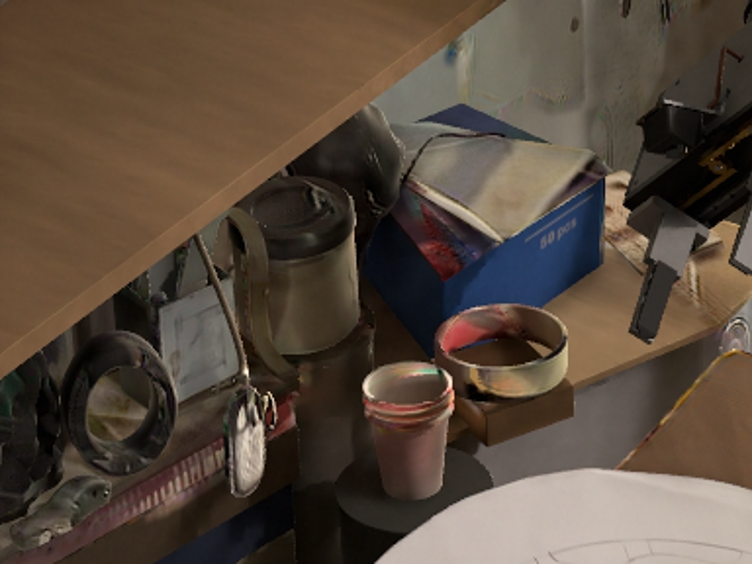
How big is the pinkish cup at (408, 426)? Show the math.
Actual size ≈ 7.4 cm
Edge pixels: (408, 362), (408, 499)
Size in the image = 499 - 362 = 137 px
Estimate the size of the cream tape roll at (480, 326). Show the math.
Actual size ≈ 7.4 cm
Edge pixels: (434, 353), (567, 353)
Size in the image = 567 - 434 = 133 px
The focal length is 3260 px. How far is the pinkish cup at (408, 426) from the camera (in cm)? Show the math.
Depth = focal length × actual size / size in the image = 3260 × 7.4 / 137 = 176.1 cm
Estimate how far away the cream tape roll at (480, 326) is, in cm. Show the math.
Depth = focal length × actual size / size in the image = 3260 × 7.4 / 133 = 181.4 cm
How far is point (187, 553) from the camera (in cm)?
176.3
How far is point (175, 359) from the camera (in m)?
1.725
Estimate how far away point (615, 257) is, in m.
1.988
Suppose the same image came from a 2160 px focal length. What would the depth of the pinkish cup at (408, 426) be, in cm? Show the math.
Depth = focal length × actual size / size in the image = 2160 × 7.4 / 137 = 116.7 cm
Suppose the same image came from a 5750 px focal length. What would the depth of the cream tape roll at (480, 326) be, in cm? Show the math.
Depth = focal length × actual size / size in the image = 5750 × 7.4 / 133 = 319.9 cm
